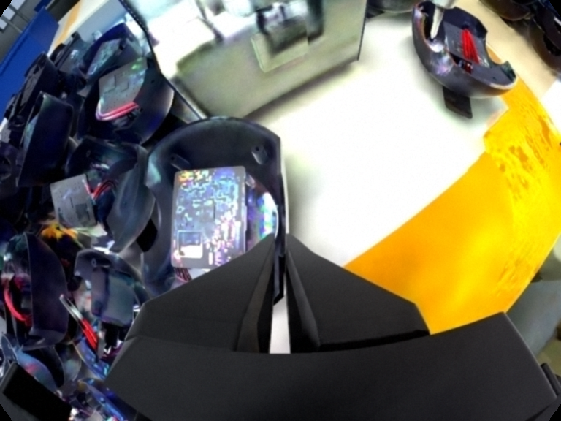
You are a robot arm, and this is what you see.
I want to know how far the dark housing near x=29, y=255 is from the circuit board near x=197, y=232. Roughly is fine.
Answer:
approximately 13 cm
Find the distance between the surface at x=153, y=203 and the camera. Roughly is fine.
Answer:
approximately 15 cm
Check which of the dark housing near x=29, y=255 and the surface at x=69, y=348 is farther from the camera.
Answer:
the surface at x=69, y=348
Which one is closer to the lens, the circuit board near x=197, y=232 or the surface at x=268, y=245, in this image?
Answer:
the surface at x=268, y=245
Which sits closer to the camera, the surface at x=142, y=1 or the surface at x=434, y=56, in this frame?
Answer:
the surface at x=142, y=1
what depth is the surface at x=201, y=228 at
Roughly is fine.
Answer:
approximately 11 cm
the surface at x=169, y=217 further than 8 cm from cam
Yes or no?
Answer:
yes
